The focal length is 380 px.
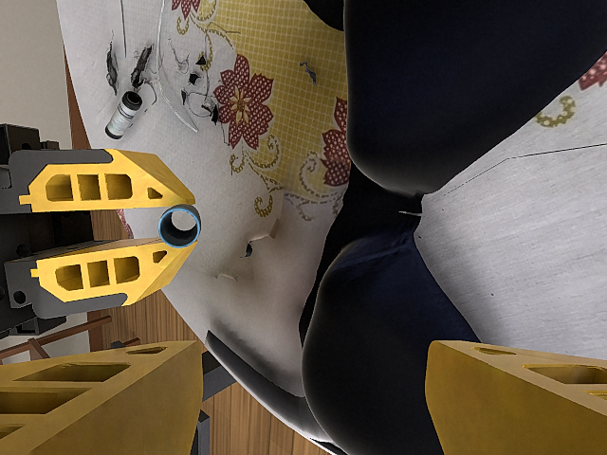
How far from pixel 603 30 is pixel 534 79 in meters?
0.025

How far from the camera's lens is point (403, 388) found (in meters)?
0.172

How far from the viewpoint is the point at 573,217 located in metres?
0.178

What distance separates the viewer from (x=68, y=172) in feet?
0.508

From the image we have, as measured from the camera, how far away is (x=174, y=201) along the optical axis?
0.166 meters

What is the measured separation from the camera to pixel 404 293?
0.175 metres

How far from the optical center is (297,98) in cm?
26.5

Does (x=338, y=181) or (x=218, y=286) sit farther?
(x=218, y=286)

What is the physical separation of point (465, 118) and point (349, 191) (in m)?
0.080

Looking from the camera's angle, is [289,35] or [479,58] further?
[289,35]

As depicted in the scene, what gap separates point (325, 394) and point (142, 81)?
0.343 m

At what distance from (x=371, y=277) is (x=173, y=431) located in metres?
0.127

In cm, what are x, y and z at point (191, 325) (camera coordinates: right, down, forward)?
(-11.9, 10.3, 40.0)

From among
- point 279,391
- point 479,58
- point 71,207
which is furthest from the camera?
point 279,391

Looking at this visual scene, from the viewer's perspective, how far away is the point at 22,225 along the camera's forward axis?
172 millimetres

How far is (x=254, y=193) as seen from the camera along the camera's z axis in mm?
307

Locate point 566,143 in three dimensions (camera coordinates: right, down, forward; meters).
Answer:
(0.116, -0.037, 0.176)
